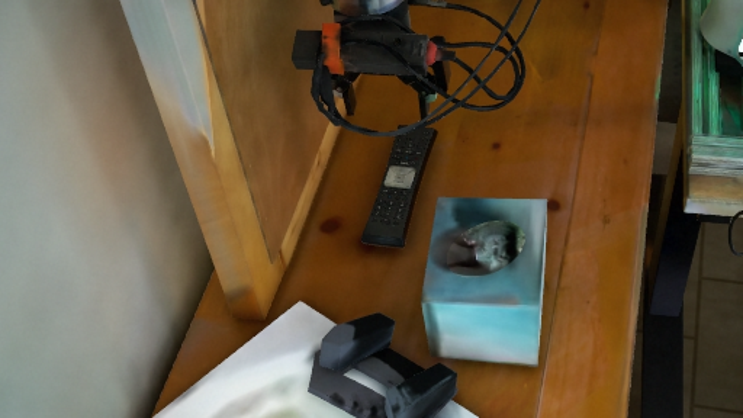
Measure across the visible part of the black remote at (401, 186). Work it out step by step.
Physical span ≈ 4.7 cm
Opposite edges: (381, 180), (419, 191)
Span in pixels = √((419 - 381)² + (191 - 180)²) = 40 px
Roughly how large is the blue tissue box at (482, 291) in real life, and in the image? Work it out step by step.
Physical span ≈ 17.3 cm
Opposite edges: (477, 361), (489, 198)
Span in pixels = √((489 - 477)² + (361 - 198)²) = 163 px
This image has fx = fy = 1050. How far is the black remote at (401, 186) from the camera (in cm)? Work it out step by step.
Depth = focal length × physical span / span in pixels = 1050 × 4.7 / 40 = 123.4 cm
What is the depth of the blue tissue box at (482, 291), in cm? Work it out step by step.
Depth = focal length × physical span / span in pixels = 1050 × 17.3 / 163 = 111.4 cm
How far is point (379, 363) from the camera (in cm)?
111.0
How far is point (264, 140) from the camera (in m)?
1.109
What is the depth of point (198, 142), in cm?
97.9
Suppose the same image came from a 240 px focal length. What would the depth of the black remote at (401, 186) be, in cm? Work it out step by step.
Depth = focal length × physical span / span in pixels = 240 × 4.7 / 40 = 28.2 cm
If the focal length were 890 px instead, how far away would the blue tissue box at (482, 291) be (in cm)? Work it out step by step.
Depth = focal length × physical span / span in pixels = 890 × 17.3 / 163 = 94.5 cm
